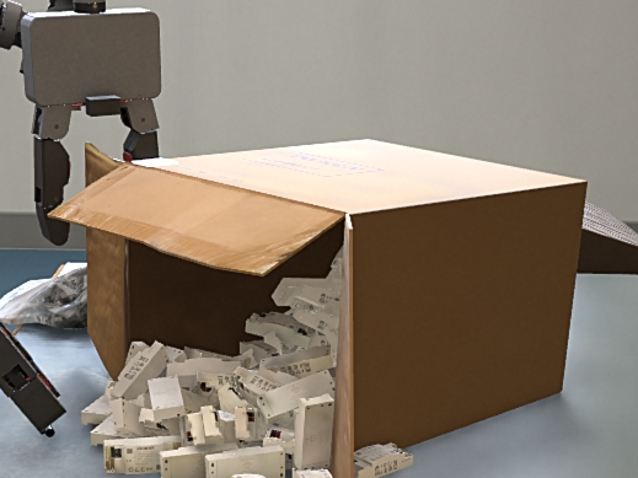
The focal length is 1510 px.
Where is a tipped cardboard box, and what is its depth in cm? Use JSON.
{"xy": [437, 327], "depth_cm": 182.9}
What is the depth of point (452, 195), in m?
1.80
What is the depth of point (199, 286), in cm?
204.6
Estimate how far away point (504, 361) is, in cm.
193.5
